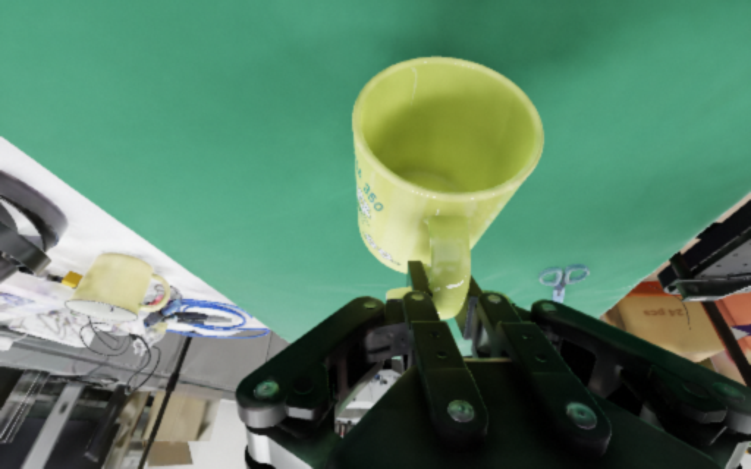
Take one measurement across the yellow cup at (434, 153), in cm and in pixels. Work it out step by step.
Real size ≈ 12.0 cm
Edges: (379, 260), (481, 64)
Size in pixels = √((481 - 379)² + (260 - 64)²) = 221 px
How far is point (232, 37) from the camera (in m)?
0.211
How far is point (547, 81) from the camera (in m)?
0.230
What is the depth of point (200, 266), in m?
0.501
